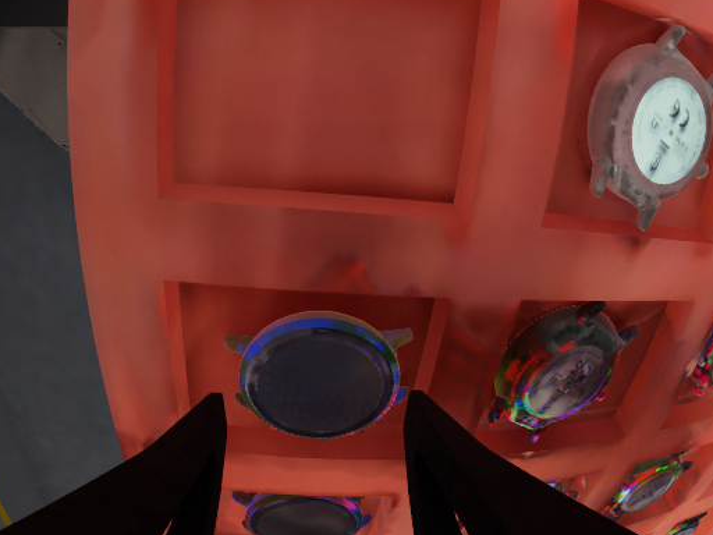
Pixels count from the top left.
The round watch seen at 290,362 lies at roughly 11.3 cm from the camera.
The distance between the lens and the spot at pixel 308,435 is 12.6 cm.
From the camera's viewpoint, the closer of the spot at pixel 121,369 and the spot at pixel 247,505 is the spot at pixel 121,369.
Weighing the spot at pixel 314,468 against the spot at pixel 561,283 for camera distance, the nearer is the spot at pixel 561,283.
From the lens, the spot at pixel 568,308 is about 12.4 cm away.
The depth of the spot at pixel 364,364 is 11.5 cm.
Between the round watch seen at 290,362 and the spot at pixel 364,364, the distance is 1.8 cm.
The estimated distance from the spot at pixel 568,308 to the spot at pixel 247,505 is 12.4 cm.
